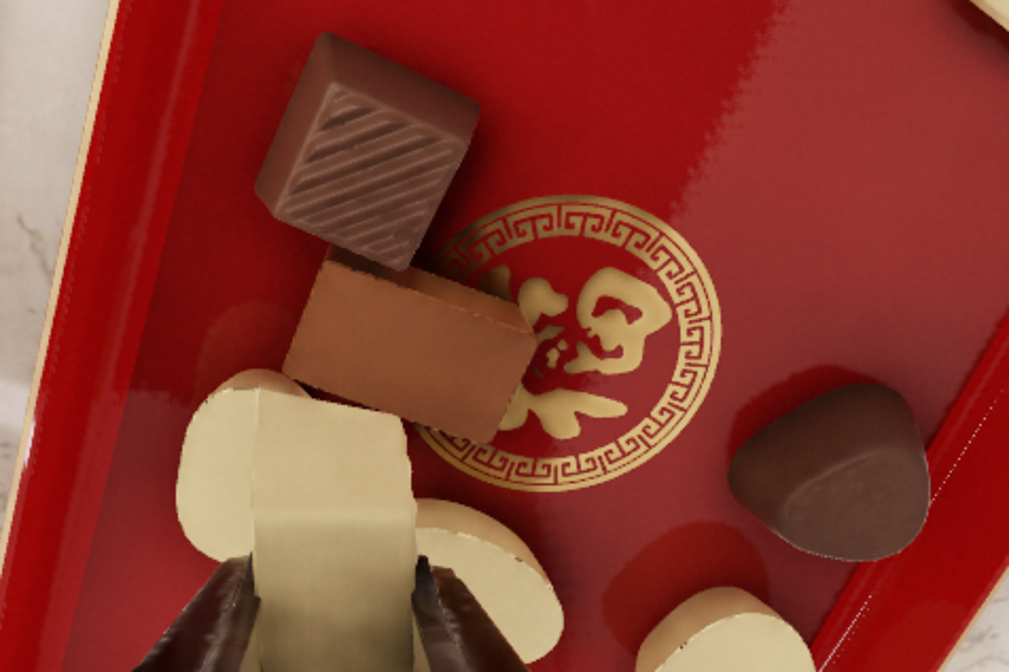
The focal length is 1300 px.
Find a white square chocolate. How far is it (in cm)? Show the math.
Position in the image: (359, 552)
Opposite edges: (252, 554), (417, 554)
Size in pixels = 417 − 252 = 165 px
Physical size ≈ 1.7 cm
Distance from the camera = focal length × physical size ÷ size in pixels = 1300 × 1.7 ÷ 165 = 13.4 cm
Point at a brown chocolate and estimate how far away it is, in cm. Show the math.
Position in the image: (416, 372)
Opposite edges: (305, 305), (518, 383)
Size in pixels = √((518 − 305)² + (383 − 305)²) = 227 px
Physical size ≈ 3.6 cm
Distance from the camera = focal length × physical size ÷ size in pixels = 1300 × 3.6 ÷ 227 = 20.6 cm
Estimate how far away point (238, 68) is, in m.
0.196
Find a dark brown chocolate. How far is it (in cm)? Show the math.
Position in the image: (804, 475)
Opposite edges: (760, 523), (921, 442)
Size in pixels = √((921 − 760)² + (523 − 442)²) = 180 px
Physical size ≈ 3.0 cm
Distance from the camera = focal length × physical size ÷ size in pixels = 1300 × 3.0 ÷ 180 = 21.7 cm
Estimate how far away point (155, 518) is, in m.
0.236
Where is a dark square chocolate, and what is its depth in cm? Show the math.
Position in the image: (361, 153)
Opposite edges: (327, 241), (404, 65)
Size in pixels = √((404 − 327)² + (241 − 65)²) = 192 px
Physical size ≈ 2.9 cm
Distance from the camera = focal length × physical size ÷ size in pixels = 1300 × 2.9 ÷ 192 = 19.6 cm
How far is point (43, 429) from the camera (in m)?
0.206
